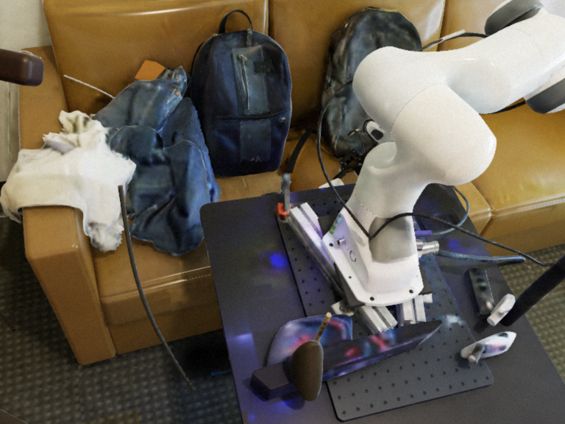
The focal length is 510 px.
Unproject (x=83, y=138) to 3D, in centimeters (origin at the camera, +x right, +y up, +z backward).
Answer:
(-44.8, 16.6, -115.6)

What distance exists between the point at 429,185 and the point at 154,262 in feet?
2.347

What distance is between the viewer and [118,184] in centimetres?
122.2

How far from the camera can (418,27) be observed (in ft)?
5.334

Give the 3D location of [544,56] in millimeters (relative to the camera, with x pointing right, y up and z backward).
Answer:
(394, 234, -773)

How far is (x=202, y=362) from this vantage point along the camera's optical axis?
1.639 metres

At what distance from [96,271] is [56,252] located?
0.868 feet

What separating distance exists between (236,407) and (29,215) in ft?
2.813

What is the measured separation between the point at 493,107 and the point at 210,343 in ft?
3.954

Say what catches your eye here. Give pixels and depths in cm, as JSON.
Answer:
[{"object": "cream white cloth", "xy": [93, 168], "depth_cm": 118.9}, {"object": "dark blue bag", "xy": [225, 83], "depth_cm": 137.5}]

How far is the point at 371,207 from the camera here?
889 millimetres

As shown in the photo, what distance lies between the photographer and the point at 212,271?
102.0cm

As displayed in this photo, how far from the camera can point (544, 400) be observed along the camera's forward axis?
37.05 inches

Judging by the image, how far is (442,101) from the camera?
713mm

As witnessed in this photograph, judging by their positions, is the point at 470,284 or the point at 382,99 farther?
the point at 470,284

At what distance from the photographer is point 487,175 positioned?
65.97 inches

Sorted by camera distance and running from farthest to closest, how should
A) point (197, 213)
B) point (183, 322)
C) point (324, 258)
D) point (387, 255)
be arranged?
1. point (183, 322)
2. point (197, 213)
3. point (324, 258)
4. point (387, 255)

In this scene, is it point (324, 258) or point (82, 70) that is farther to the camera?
point (82, 70)
